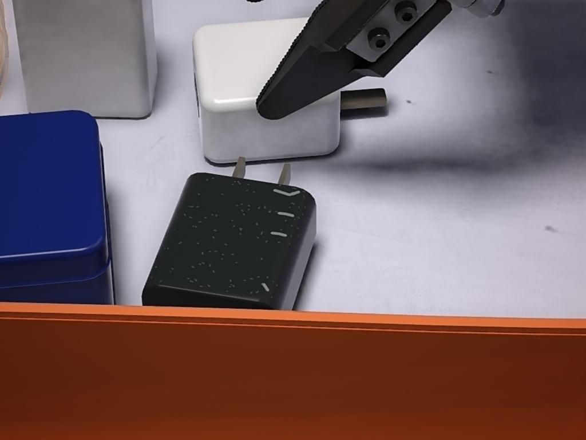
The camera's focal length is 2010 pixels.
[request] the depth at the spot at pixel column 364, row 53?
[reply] Around 0.496 meters.
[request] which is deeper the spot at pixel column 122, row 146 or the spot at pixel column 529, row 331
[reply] The spot at pixel column 122, row 146 lies farther out.
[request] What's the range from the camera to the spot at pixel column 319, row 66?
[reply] It's 0.505 meters away.
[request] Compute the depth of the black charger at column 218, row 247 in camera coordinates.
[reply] Depth: 0.493 meters.
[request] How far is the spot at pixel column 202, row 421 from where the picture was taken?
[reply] That's 0.466 meters.
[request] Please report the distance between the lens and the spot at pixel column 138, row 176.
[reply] I'd estimate 0.542 meters.
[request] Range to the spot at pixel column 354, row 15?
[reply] 0.487 meters, roughly.
